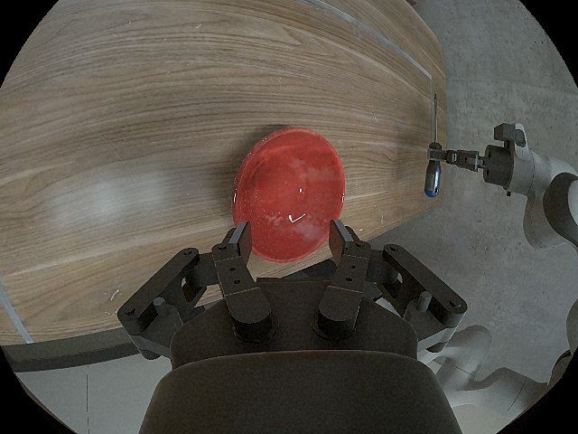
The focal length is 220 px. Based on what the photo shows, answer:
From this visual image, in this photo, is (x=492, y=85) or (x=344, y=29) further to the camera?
(x=492, y=85)

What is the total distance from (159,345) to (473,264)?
1.064 metres

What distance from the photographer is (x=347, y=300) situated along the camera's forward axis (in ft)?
0.206

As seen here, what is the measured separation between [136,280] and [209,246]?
4.18 inches

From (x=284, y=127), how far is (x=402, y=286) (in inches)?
9.88

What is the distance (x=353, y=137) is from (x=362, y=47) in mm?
197

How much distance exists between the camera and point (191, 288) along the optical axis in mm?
107

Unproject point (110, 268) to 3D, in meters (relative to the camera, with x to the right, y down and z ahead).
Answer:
(-0.208, 0.059, 0.189)

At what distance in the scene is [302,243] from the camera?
11.69 inches

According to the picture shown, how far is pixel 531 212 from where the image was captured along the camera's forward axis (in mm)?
205

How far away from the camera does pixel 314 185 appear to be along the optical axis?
0.312 metres

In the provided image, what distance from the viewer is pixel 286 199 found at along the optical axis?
30.8 centimetres

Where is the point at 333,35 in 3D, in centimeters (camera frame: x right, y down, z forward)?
(7.7, -31.0, 27.7)

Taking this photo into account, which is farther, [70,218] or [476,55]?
[476,55]

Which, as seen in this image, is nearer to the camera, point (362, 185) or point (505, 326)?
point (362, 185)

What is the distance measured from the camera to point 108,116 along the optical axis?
0.152 m

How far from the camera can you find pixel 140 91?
6.48 inches
